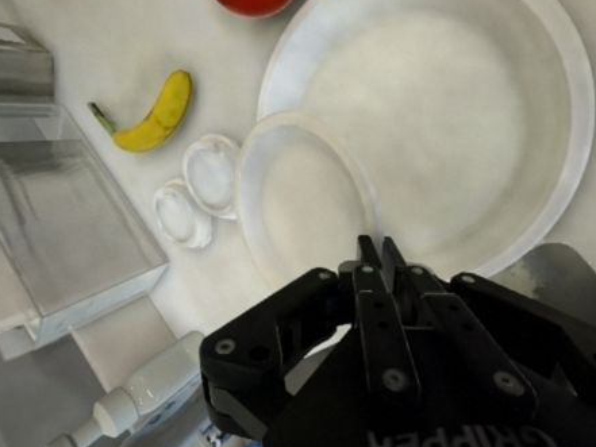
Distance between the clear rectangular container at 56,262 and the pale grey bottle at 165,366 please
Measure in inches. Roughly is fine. ~7 inches
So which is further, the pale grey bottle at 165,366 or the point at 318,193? the pale grey bottle at 165,366
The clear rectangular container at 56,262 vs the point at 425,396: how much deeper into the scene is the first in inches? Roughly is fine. ~11 inches
